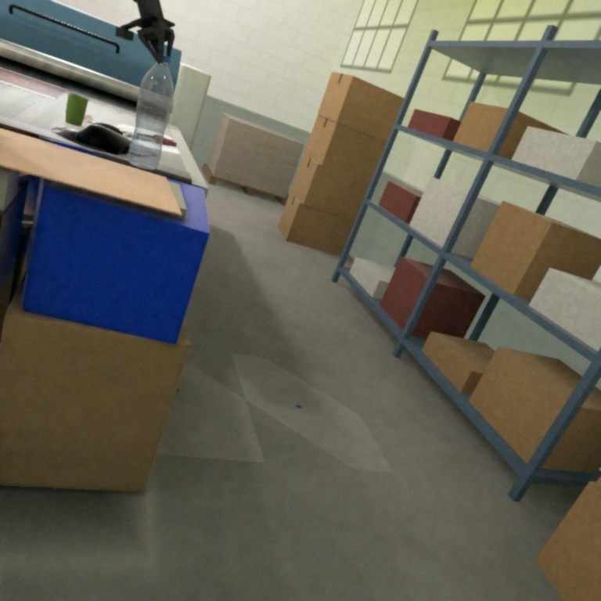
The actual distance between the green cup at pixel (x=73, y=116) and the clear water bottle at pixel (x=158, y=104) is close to 0.76 m.
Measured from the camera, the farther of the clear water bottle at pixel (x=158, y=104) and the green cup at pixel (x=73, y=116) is the green cup.
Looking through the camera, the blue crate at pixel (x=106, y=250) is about 1.23 m away.
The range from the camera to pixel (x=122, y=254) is 1.25 m.
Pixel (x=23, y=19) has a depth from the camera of 2.62 m.
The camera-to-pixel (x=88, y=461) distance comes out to 1.47 m.
